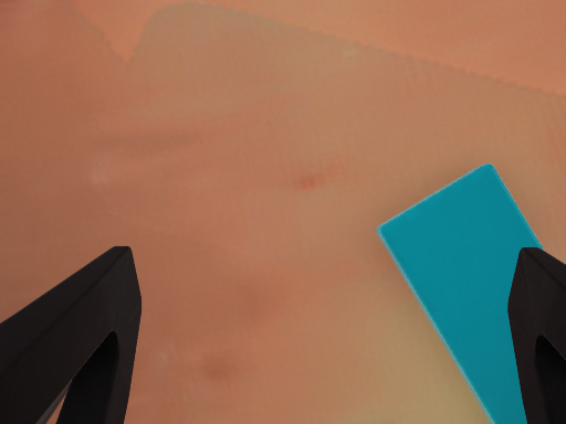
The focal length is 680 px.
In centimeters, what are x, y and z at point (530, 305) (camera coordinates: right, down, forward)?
(3.9, 1.5, 10.6)

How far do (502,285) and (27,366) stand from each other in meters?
0.169

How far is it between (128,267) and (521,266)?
0.065m

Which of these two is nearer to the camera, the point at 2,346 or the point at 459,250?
the point at 2,346

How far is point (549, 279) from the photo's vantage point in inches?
3.82

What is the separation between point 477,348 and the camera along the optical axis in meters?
0.213

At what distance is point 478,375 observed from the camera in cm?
21.3

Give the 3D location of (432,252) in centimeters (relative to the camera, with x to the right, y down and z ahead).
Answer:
(4.7, 1.3, 21.4)

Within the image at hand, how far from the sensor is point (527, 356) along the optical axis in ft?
0.352

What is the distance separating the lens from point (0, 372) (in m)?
0.071

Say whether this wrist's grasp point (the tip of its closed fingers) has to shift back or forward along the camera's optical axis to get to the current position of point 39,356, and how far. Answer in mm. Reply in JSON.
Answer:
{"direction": "back", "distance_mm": 38}

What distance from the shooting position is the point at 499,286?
214 millimetres

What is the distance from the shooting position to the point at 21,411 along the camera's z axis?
7.5cm

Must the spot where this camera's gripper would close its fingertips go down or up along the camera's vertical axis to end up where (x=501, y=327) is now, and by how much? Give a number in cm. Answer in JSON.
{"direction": "down", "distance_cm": 2.6}

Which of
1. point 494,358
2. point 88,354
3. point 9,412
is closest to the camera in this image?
point 9,412

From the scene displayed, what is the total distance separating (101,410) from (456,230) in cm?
14.1

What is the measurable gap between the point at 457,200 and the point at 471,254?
1.8 centimetres

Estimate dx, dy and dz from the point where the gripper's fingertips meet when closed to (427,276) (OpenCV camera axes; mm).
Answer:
(39, 10, 97)

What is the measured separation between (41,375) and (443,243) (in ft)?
0.512

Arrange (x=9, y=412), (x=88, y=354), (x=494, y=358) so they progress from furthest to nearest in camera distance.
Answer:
1. (x=494, y=358)
2. (x=88, y=354)
3. (x=9, y=412)

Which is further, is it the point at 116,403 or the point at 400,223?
the point at 400,223

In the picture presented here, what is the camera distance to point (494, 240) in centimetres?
21.4

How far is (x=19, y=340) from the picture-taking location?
7.8 cm

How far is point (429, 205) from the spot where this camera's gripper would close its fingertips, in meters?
0.106

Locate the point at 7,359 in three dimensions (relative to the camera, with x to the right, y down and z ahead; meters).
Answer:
(-0.030, 0.016, 0.074)

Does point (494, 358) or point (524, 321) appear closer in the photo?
point (524, 321)

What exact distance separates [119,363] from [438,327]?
0.131 metres
